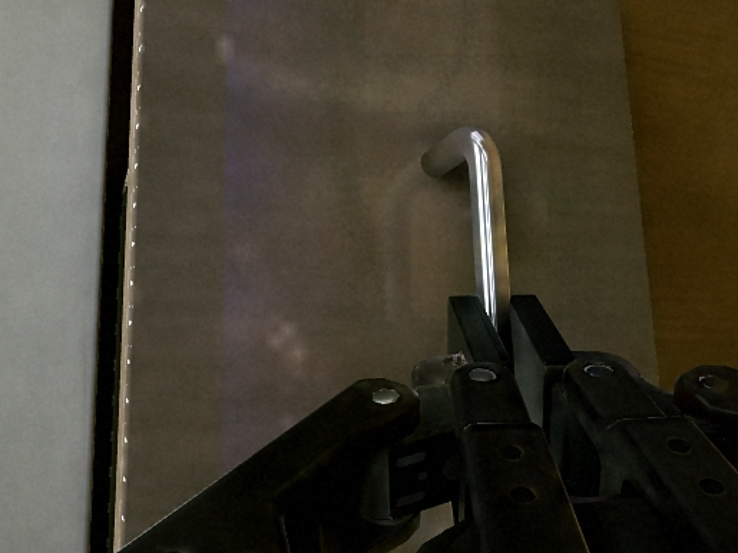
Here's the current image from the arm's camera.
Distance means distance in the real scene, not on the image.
- Distance between the spot at pixel x=340, y=70 and the spot at pixel x=616, y=463 please
- 130 mm
- Could you estimate how far the spot at pixel x=238, y=39 is from the camera?
- 186 mm
- Estimate how far the spot at pixel x=354, y=75 lies from the spot at pixel x=720, y=472 in the physical scene.
- 140 mm
- How much distance lies between the spot at pixel x=662, y=523 and the spot at pixel x=718, y=218, point to point?
- 264 mm
- Could you estimate how far the spot at pixel x=354, y=75 is from the camera?
- 198 mm
- What is the distance between the camera and the spot at pixel x=718, y=218?
- 321 mm
- is the spot at pixel x=720, y=472 closer than 60 mm to the camera
- nope
- What distance separates the spot at pixel x=340, y=70 from the camera?
- 196 mm
